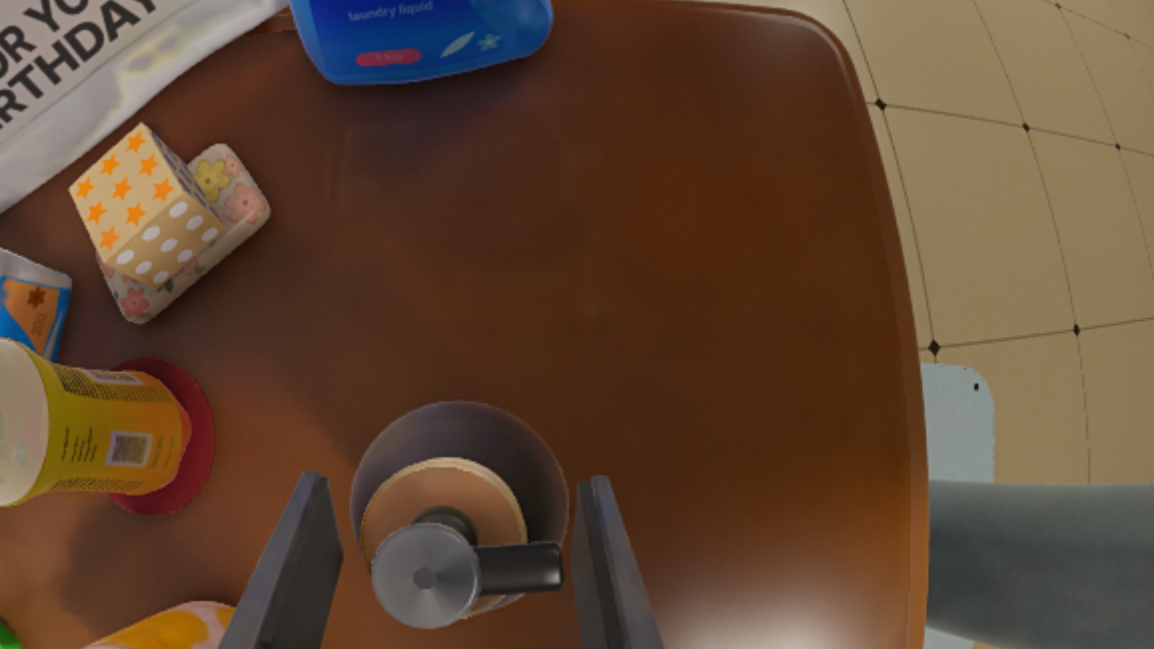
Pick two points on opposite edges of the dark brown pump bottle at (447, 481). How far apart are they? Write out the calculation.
Physical size ~ 6.6 cm
Opposite edges: (351, 496), (558, 464)
Apparent size = sqrt((558 - 351)**2 + (496 - 464)**2) = 209 px
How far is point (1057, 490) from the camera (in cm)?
34.1
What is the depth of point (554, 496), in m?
0.176
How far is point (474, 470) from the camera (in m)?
0.131
